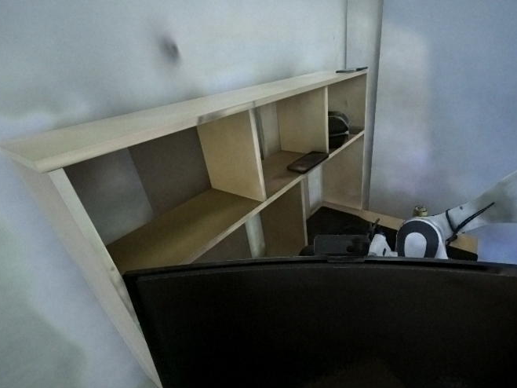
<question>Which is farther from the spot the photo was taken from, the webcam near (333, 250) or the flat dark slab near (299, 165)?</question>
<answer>The flat dark slab</answer>
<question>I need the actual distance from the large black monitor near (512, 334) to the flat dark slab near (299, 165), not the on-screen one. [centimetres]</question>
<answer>Approx. 68.6 cm</answer>
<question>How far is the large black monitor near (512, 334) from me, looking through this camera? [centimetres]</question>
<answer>Approx. 43.9 cm</answer>
